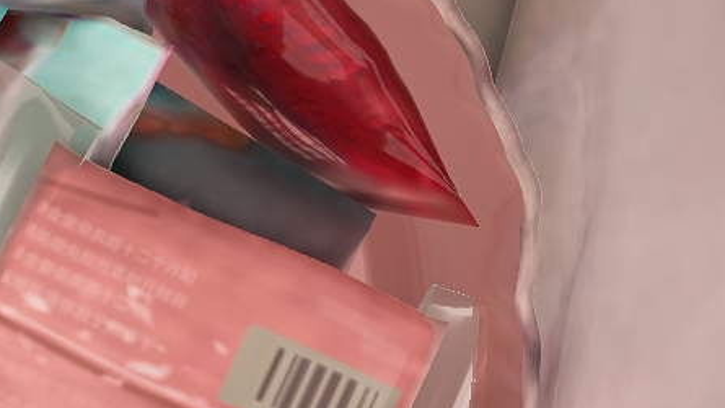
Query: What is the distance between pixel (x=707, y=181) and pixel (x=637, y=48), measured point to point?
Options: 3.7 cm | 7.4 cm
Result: 3.7 cm
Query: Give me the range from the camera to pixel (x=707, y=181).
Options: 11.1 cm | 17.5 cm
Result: 11.1 cm
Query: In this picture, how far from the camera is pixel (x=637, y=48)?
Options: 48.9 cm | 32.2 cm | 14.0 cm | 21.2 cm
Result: 14.0 cm
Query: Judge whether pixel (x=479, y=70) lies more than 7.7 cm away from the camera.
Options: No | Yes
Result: Yes
